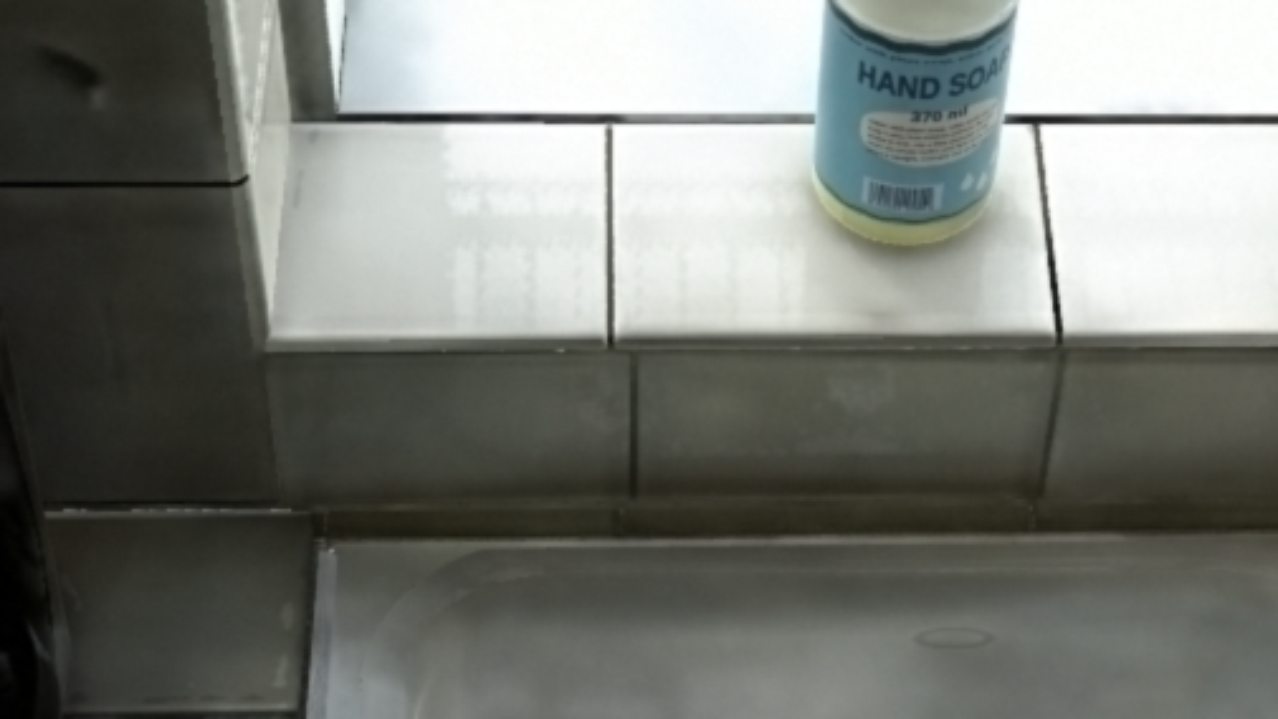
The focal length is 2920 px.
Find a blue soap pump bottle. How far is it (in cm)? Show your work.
Location: (924, 82)
Edges: (820, 59), (1009, 76)
Size in the image = √((1009 − 820)² + (76 − 59)²) = 190 px
Real size ≈ 6.6 cm
Depth = focal length × real size ÷ size in the image = 2920 × 6.6 ÷ 190 = 101.4 cm
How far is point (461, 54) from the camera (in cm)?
111.4
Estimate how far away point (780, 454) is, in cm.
107.0
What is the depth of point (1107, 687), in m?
1.114
